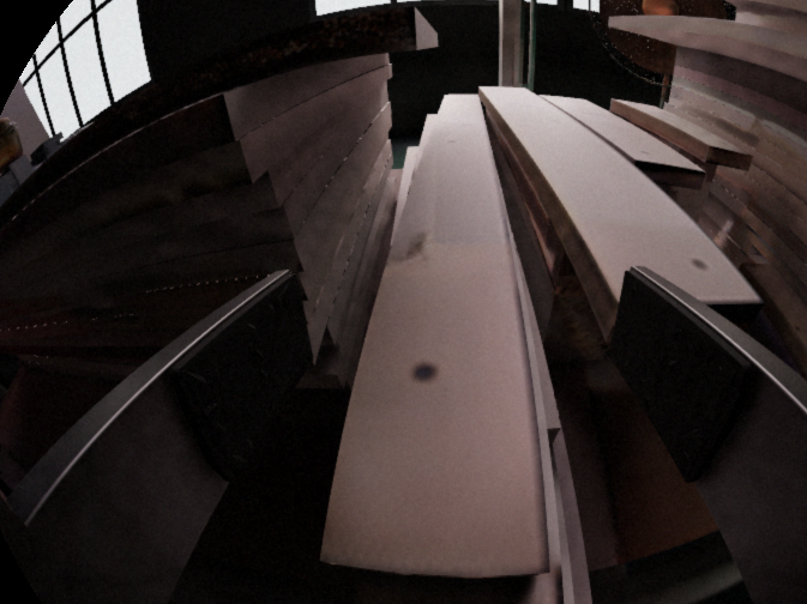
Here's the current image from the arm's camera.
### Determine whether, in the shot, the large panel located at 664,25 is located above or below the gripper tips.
The large panel located at 664,25 appears above the gripper tips in the shot.

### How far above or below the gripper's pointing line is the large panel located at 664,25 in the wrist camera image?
Offset is 23.2 cm up.

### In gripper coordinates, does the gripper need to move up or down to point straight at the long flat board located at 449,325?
Move down.

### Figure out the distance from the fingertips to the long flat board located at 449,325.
Something like 4.7 cm.

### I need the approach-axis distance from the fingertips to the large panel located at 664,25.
Approx. 28.2 cm.

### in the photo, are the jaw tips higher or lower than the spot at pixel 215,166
The jaw tips are lower in the photo.

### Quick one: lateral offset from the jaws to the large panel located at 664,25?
22.7 cm to the right or so.

